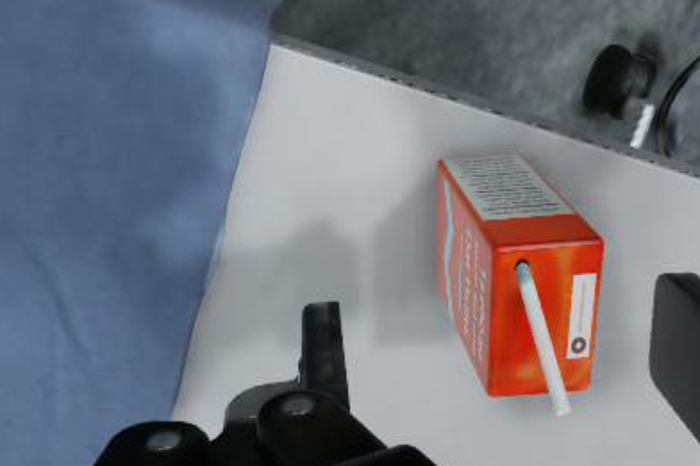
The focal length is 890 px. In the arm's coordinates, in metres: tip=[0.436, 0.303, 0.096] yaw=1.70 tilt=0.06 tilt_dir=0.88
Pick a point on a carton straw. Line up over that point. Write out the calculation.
Carton straw: at (534, 315)
Where the gripper would land: (384, 121)
Gap right in the picture ≈ 0.027 m
Gap up in the picture ≈ -0.032 m
Picture right, in the arm's axes = (cos(yaw), sin(yaw)) = (cos(1.70), sin(1.70)) = (-0.129, 0.992)
Picture up, in the arm's axes = (-sin(yaw), cos(yaw)) = (-0.992, -0.129)
Move = gap right * picture right + gap up * picture up = 0.027 * (-0.129, 0.992) + (-0.032) * (-0.992, -0.129) = (0.028, 0.031) m
Target = tip + move = (0.436, 0.303) + (0.028, 0.031) = (0.464, 0.334) m
Distance to move = sqrt(0.028^2 + 0.031^2) = 0.042 m
Lined up before moving (within 0.02 m)? 0.042 >= 0.02, so no
